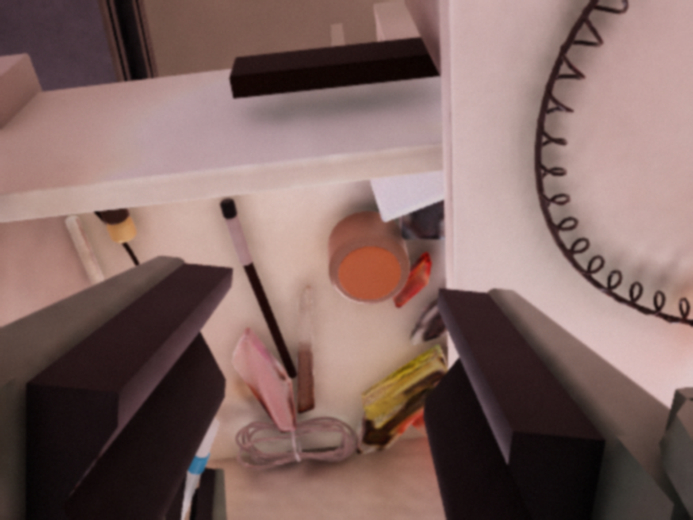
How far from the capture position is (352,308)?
15.35 inches

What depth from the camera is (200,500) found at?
1.087 ft

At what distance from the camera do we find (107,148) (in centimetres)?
26.0

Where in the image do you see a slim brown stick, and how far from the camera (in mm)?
(309, 404), 428 mm

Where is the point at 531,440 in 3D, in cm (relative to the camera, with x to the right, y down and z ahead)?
(1.5, 1.5, 5.3)

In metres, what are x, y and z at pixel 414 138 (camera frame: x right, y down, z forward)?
(0.025, -0.044, 0.237)

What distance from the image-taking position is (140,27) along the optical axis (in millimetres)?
615

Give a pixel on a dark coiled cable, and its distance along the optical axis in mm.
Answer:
(582, 18), 154 mm

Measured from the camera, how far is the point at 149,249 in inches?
14.22

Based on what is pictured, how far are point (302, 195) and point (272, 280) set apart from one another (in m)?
0.058

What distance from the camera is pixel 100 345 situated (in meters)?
0.063

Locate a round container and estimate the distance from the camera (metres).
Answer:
(356, 236), 0.331 metres

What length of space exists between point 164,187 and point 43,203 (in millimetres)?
45

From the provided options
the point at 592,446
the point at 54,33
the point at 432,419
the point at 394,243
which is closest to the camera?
the point at 592,446

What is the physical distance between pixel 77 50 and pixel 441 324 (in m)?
0.363

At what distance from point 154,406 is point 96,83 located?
52.0 centimetres

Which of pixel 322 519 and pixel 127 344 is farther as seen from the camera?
pixel 322 519

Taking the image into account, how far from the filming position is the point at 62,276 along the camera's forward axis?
1.097ft

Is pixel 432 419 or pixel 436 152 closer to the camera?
pixel 432 419

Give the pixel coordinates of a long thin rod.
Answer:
[77,229]

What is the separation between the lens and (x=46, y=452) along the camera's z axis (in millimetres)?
54
